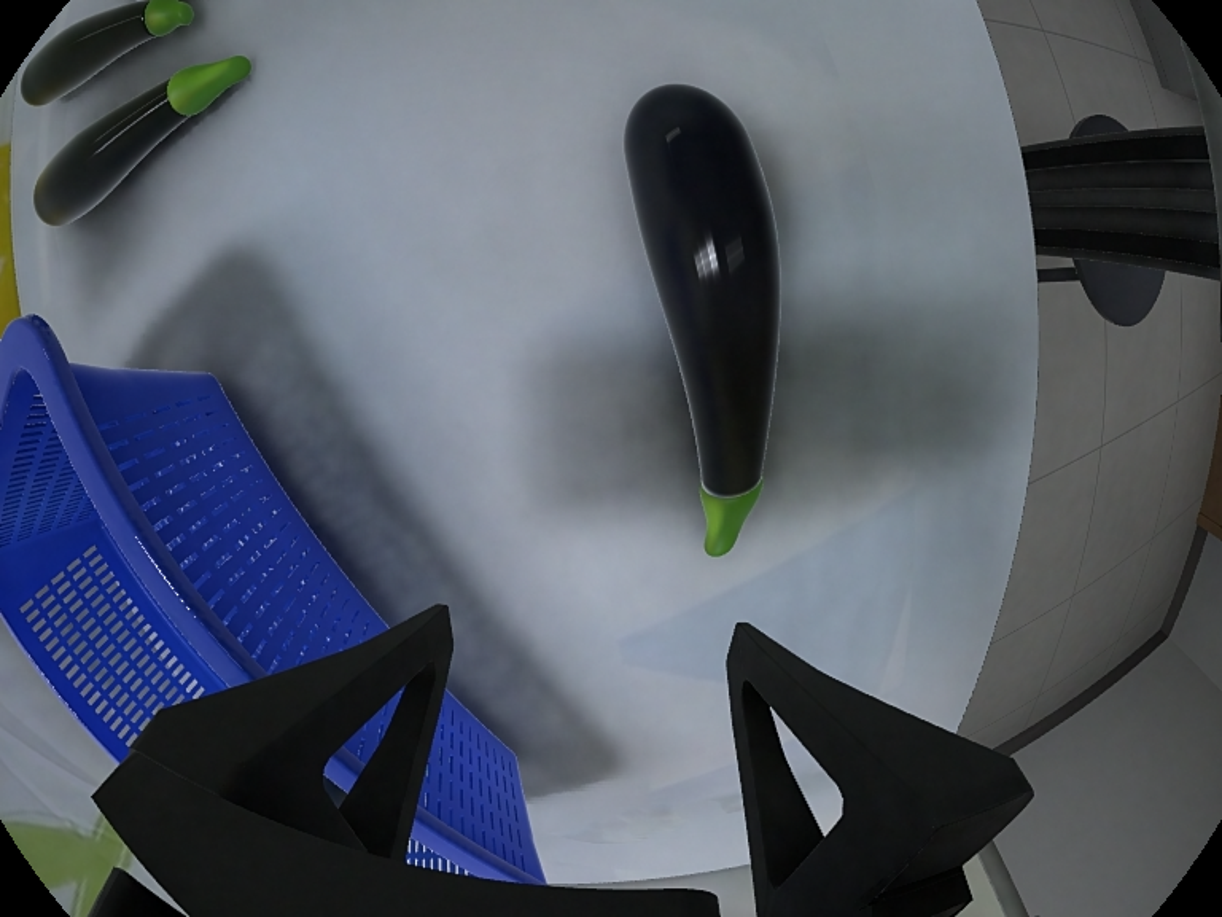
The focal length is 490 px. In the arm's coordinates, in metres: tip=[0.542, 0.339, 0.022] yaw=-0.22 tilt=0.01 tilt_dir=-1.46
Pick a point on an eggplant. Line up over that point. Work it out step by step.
Eggplant: at (212, 74)
Where the gripper would land: (598, 480)
Error right in the image ≈ -0.181 m
Error up in the image ≈ 0.185 m
Image right, in the arm's axes = (cos(yaw), sin(yaw)) = (cos(-0.22), sin(-0.22)) = (0.976, -0.218)
Image up, in the arm's axes = (-sin(yaw), cos(yaw)) = (0.218, 0.976)
Move = error right × image right + error up × image up = -0.181 × (0.976, -0.218) + 0.185 × (0.218, 0.976) = (-0.136, 0.220) m
Goal = tip + move = (0.542, 0.339) + (-0.136, 0.220) = (0.406, 0.559) m
Length of the move = √((-0.136)² + 0.220²) = 0.259 m
Lined up already (within 0.02 m)? 0.259 ≥ 0.02, so no
